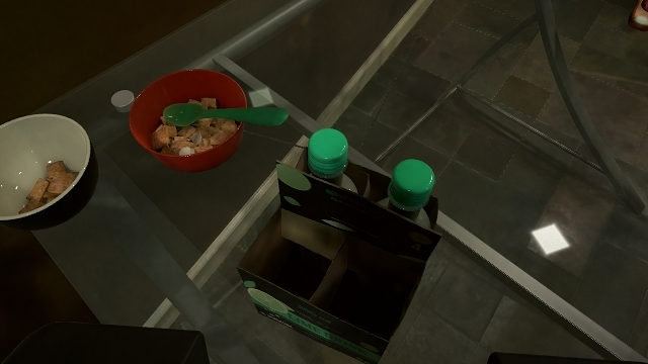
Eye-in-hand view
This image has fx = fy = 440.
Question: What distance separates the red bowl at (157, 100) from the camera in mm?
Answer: 485 millimetres

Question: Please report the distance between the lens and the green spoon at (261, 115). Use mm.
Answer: 436 millimetres

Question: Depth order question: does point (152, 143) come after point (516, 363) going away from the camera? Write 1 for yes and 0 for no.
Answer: 1

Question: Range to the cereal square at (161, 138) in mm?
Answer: 467 millimetres

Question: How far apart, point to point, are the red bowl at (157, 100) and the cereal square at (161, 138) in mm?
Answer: 48 millimetres

